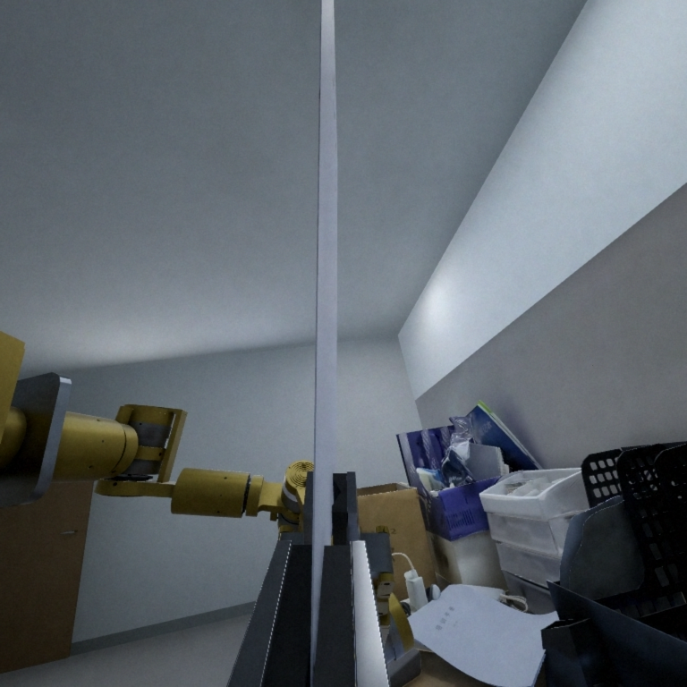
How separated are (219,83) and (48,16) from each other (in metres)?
0.567

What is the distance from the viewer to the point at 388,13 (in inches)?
48.47

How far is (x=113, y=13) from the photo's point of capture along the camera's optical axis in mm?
1109

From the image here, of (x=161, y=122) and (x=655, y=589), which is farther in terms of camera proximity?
(x=161, y=122)

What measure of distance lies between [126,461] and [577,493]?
2.932 feet

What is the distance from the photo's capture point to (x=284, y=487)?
59.9 centimetres

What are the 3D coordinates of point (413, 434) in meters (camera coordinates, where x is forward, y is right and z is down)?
(1.165, 0.268, 0.346)

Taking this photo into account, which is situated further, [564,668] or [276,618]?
[564,668]

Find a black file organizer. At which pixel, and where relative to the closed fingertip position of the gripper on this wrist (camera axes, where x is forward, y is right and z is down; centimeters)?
(580, 634), offset (33.8, 33.6, 33.7)

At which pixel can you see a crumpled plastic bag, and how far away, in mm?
(453, 479), 931 mm

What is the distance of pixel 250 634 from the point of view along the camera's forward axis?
6.4 cm

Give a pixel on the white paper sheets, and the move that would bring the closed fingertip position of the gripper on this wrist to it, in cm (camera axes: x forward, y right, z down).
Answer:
(315, 427), offset (-2.3, 0.0, -5.1)

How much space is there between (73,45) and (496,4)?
66.04 inches

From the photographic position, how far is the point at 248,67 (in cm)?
131.3

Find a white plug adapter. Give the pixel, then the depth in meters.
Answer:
(411, 578), 0.748 meters

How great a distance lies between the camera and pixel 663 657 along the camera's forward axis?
34.5 cm

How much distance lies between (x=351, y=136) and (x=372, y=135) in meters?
0.115

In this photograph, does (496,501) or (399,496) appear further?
(399,496)

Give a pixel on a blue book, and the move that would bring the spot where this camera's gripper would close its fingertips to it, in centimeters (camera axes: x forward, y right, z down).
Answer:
(487, 434), offset (89.7, 47.1, 22.4)

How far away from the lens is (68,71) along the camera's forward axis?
1.229 metres

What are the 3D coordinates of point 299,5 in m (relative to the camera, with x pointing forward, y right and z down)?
(1.168, -0.169, -1.290)

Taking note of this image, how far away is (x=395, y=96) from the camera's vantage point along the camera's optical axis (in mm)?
1511
